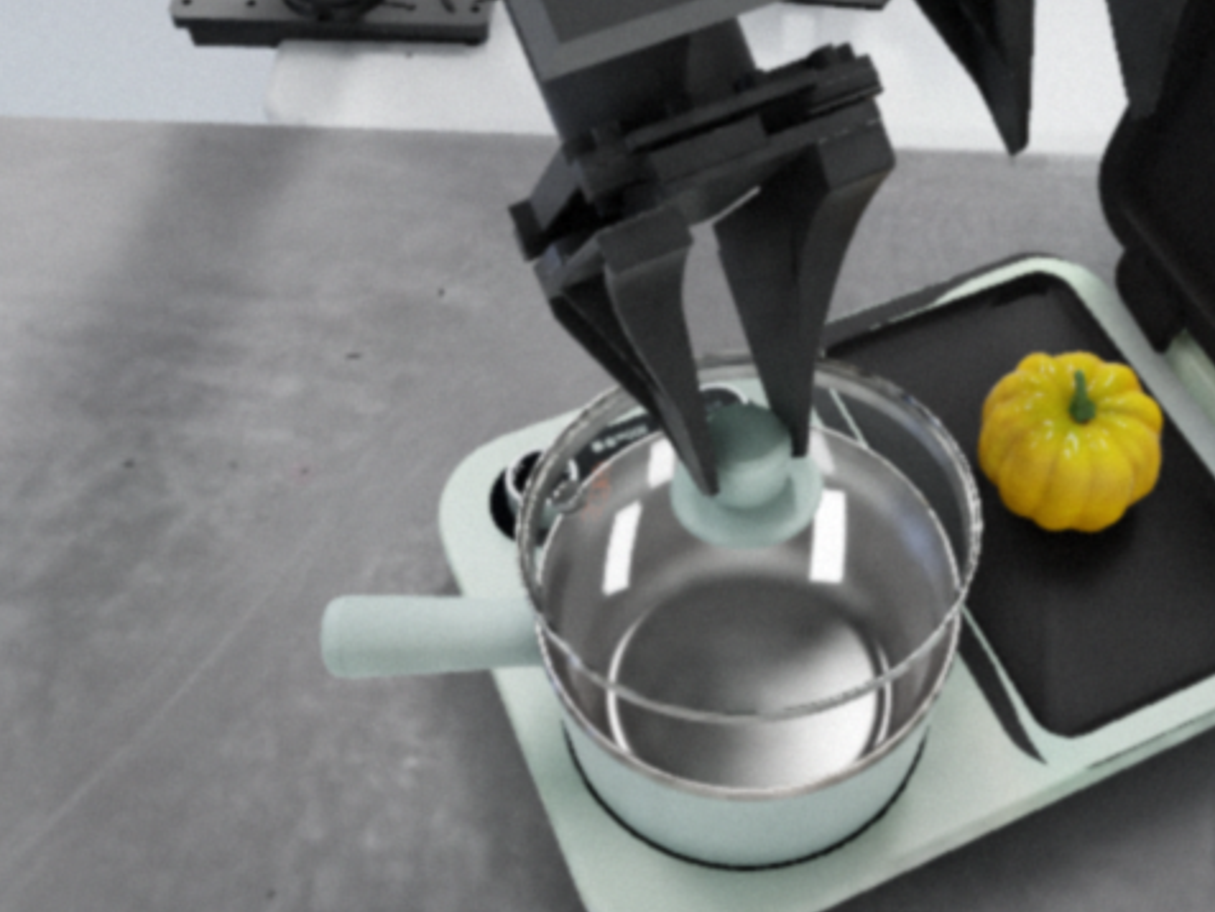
Operator: How wide should I open the fingers to get around the yellow pumpkin in centimetres? No need to be exact.
Robot: 8 cm
Operator: What's the distance from my viewpoint to the yellow pumpkin in centimetres? No need to be exact.
Robot: 57 cm
